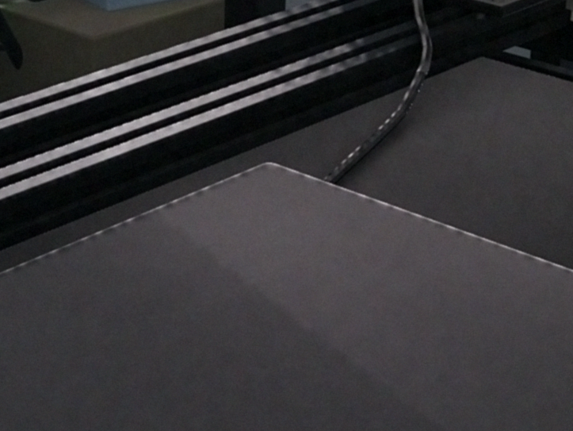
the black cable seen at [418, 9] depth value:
1.11 m
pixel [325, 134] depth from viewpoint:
1.01 m
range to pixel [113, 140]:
0.93 m
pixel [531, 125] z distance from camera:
1.03 m
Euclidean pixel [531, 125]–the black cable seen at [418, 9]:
0.13 m
